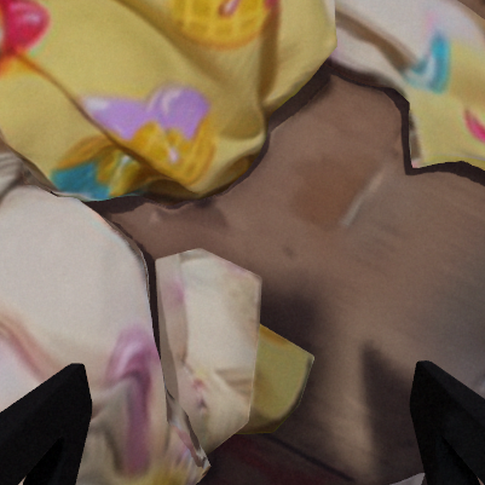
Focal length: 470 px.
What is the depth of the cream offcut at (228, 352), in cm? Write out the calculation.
Physical size ≈ 8.7 cm
Edge pixels: (171, 255), (274, 430)
Size in pixels = √((274 - 171)² + (430 - 255)²) = 203 px
Distance = focal length × physical size / size in pixels = 470 × 8.7 / 203 = 20.1 cm
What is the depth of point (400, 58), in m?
0.193
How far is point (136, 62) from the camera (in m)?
0.160
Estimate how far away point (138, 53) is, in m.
0.161
